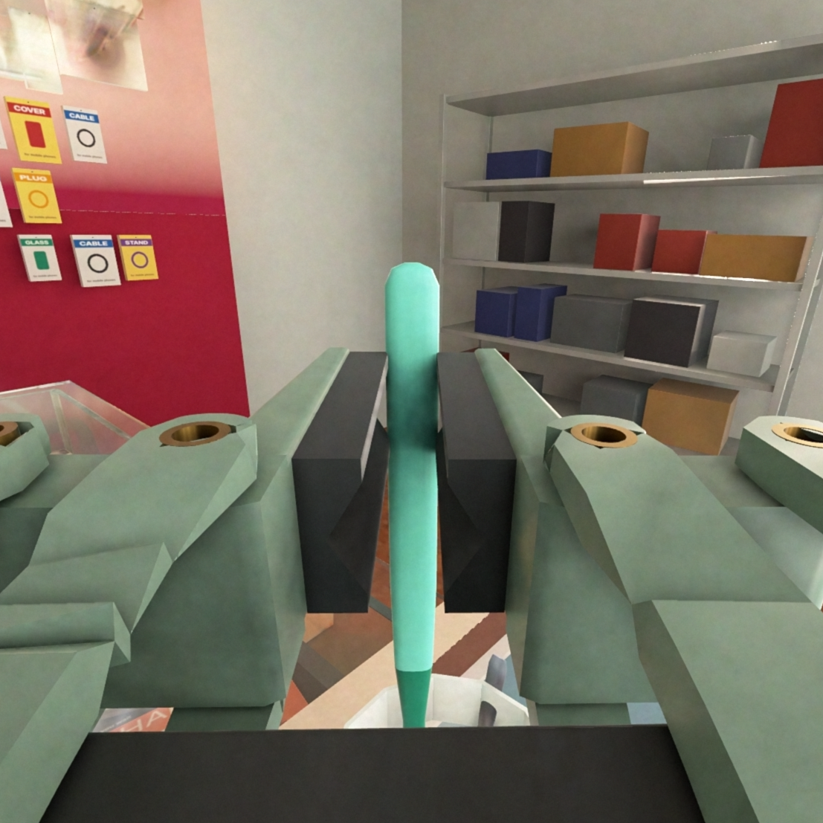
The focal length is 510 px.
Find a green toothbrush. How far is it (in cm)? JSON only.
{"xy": [416, 604], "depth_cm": 12.3}
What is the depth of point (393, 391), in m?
0.103
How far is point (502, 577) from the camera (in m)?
0.062
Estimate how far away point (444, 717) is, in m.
0.166
